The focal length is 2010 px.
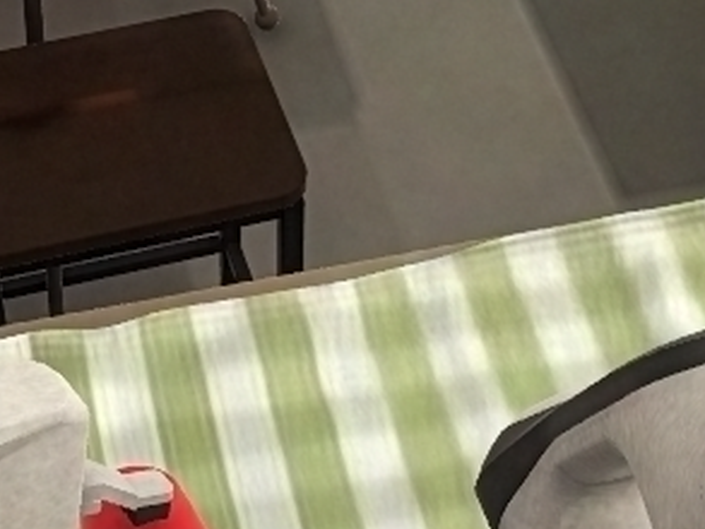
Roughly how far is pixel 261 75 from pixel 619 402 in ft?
3.71

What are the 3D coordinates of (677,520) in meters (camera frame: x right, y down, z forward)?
(0.098, 0.077, 0.617)

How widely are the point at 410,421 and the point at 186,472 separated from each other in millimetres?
136

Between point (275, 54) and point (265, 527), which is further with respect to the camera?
point (275, 54)

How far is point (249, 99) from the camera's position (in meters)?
1.78

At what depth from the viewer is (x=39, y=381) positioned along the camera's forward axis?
0.77 meters

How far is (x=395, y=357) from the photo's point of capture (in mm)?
1219

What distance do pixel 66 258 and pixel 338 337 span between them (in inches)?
20.72

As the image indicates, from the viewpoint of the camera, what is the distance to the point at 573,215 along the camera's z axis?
232.9cm

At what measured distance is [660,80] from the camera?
2477 mm

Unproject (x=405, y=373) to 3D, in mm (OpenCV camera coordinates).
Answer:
(32, 66, 1211)

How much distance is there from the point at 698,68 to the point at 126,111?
0.96 m

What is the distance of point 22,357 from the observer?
120.9 centimetres

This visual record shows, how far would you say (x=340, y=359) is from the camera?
121.6 centimetres

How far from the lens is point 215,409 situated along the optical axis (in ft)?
3.90

